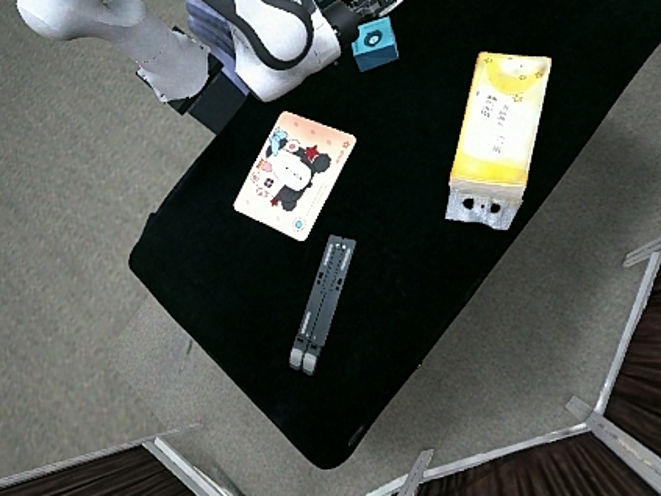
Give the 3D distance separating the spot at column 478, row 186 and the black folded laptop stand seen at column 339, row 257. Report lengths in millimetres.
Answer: 304 mm
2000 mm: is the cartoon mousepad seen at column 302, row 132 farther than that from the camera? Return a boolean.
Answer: false
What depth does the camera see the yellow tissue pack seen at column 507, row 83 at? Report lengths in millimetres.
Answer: 785 mm
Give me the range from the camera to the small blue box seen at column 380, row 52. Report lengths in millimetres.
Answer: 923 mm
